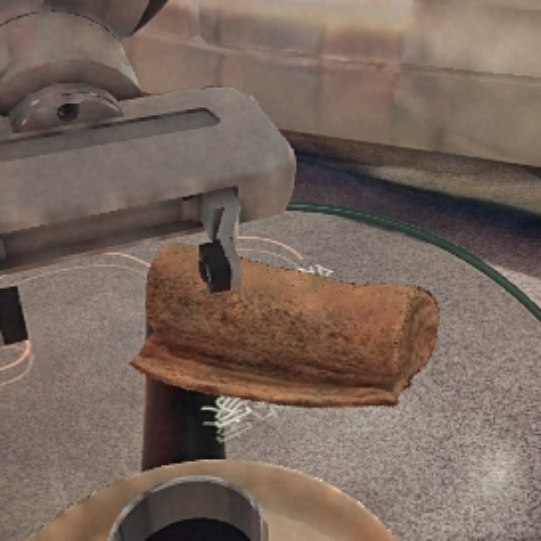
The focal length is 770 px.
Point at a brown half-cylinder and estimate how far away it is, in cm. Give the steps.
Position in the image: (261, 347)
Edges: (145, 309), (427, 361)
Span in the image = √((427 - 145)² + (361 - 309)²) = 287 px
Actual span ≈ 18.7 cm
Depth = focal length · actual span / span in the image = 770 · 18.7 / 287 = 50.2 cm
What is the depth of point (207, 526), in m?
0.327
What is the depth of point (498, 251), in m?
1.370
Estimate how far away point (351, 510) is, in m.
0.376
